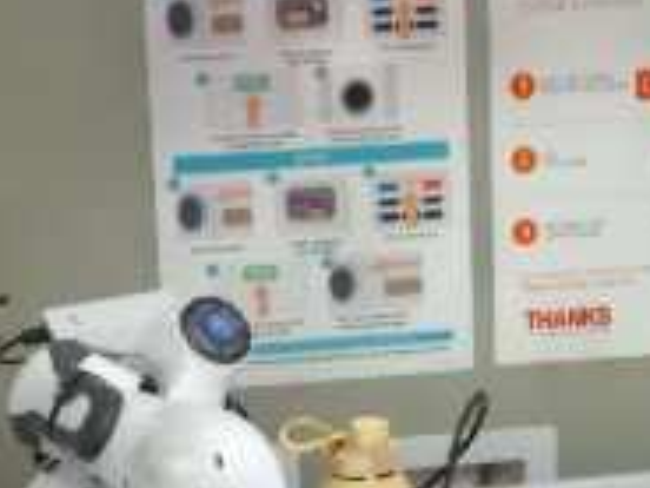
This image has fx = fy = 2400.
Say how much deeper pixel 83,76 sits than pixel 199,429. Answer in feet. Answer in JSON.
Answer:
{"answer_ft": 4.0}
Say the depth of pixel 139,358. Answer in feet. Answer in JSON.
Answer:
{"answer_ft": 6.9}
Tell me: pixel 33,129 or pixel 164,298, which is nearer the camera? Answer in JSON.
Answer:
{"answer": "pixel 164,298"}
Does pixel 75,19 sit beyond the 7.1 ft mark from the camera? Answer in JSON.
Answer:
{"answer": true}
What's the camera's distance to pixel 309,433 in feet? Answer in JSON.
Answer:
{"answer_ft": 10.2}
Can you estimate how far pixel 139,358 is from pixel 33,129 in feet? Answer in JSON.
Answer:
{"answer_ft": 3.1}
